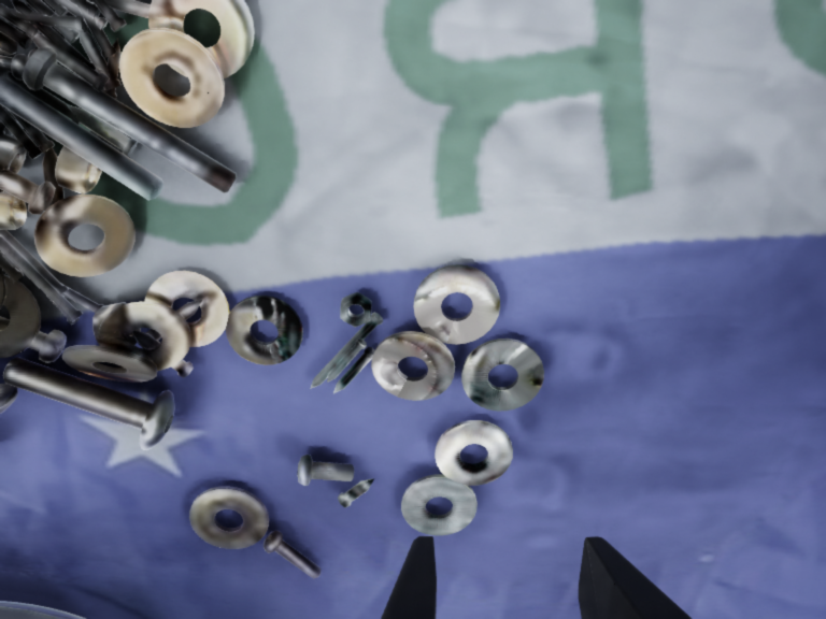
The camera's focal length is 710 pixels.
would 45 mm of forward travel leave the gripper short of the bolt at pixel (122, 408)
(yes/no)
No.

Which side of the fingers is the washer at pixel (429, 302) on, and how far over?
14 mm left.

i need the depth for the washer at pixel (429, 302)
136 mm.

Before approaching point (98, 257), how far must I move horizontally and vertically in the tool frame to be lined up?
74 mm left, 49 mm up.

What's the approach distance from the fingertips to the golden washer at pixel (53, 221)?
19 mm.

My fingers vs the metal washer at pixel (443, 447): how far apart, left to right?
10 mm left.

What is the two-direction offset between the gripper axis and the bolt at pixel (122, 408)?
73 mm left, 19 mm up.

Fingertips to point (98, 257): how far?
92 mm.

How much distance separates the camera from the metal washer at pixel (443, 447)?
150 mm.

